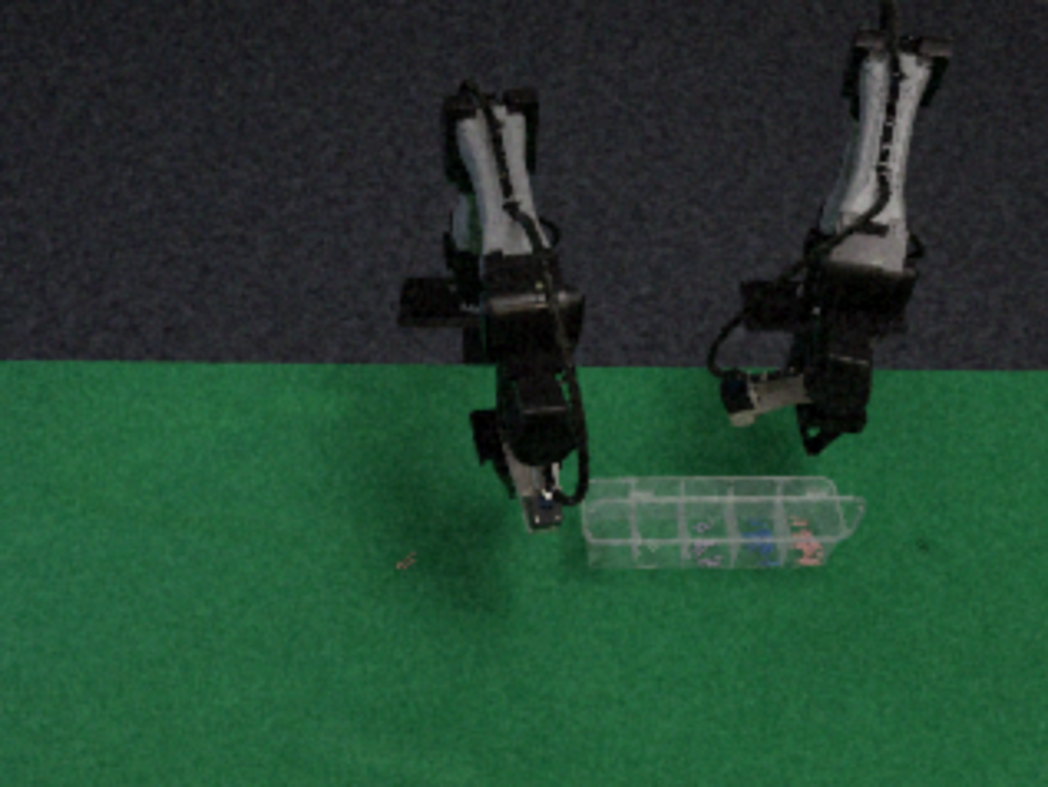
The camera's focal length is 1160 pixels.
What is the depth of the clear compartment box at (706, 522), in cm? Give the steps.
True size ≈ 28.3 cm
Endpoints: (581, 522), (858, 522)
Size in the image = 858 - 581 = 277 px
Distance = focal length × true size / size in the image = 1160 × 28.3 / 277 = 118.5 cm
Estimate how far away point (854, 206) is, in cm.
110.1
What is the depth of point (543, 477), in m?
1.11
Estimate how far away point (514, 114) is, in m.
1.09
